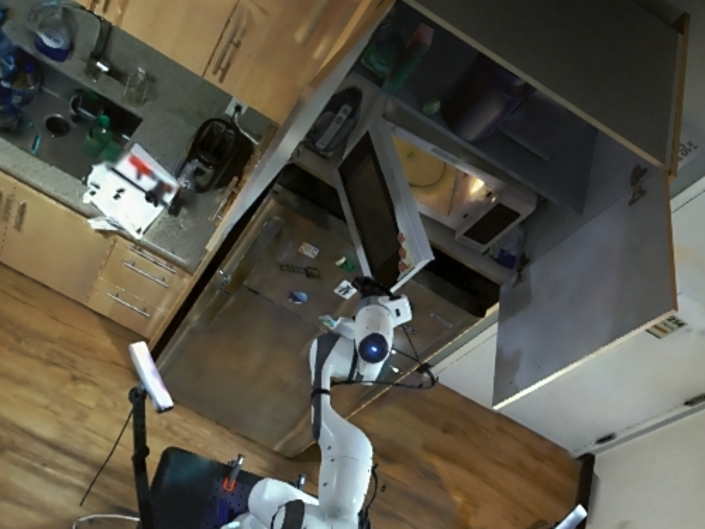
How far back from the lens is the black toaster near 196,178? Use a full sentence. The black toaster near 196,178 sits 3.20 metres from the camera.
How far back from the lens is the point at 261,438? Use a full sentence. The point at 261,438 sits 3.74 metres from the camera.
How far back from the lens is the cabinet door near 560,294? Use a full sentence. The cabinet door near 560,294 sits 2.22 metres from the camera.
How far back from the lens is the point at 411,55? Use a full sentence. The point at 411,55 sits 2.05 metres from the camera.
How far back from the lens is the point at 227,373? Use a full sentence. The point at 227,373 sits 3.35 metres from the camera.
